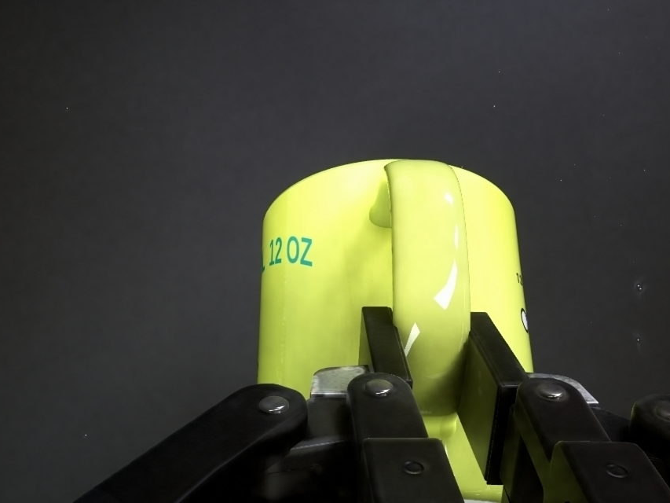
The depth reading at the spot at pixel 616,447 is 10.4 centimetres.
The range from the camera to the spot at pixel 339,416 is 12.8 centimetres.
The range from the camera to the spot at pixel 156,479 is 9.9 centimetres.
